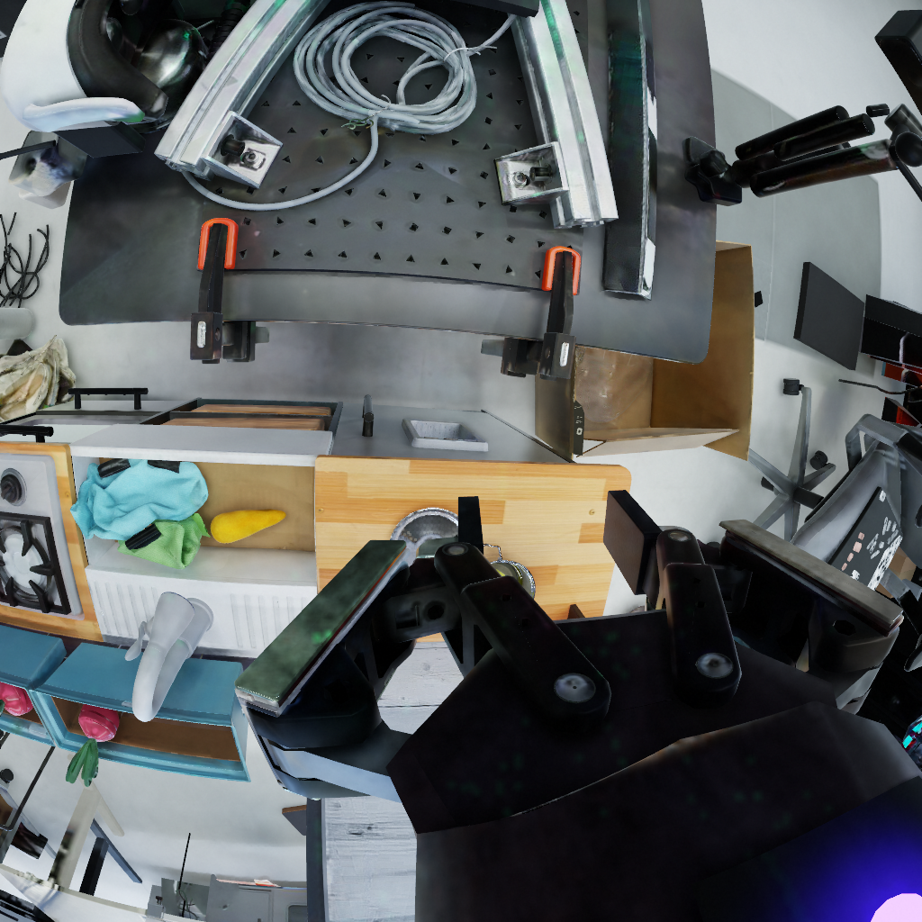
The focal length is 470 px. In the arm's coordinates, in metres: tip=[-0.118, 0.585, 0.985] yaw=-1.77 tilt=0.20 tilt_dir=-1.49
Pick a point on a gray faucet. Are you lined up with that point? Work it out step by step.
Gray faucet: at (154, 679)
Where the gripper would land: (388, 366)
Error right in the image ≈ -0.269 m
Error up in the image ≈ -0.192 m
Image right, in the arm's axes = (cos(yaw), sin(yaw)) = (cos(-1.77), sin(-1.77)) = (-0.198, -0.980)
Image up, in the arm's axes = (-sin(yaw), cos(yaw)) = (0.980, -0.198)
Move = error right · image right + error up · image up = -0.269 · (-0.198, -0.980) + (-0.192) · (0.980, -0.198) = (-0.135, 0.302) m
Target = tip + move = (-0.118, 0.585) + (-0.135, 0.302) = (-0.253, 0.887) m
Length of the move = √((-0.135)² + 0.302²) = 0.331 m
Lined up (within 0.02 m)? 0.331 ≥ 0.02, so no
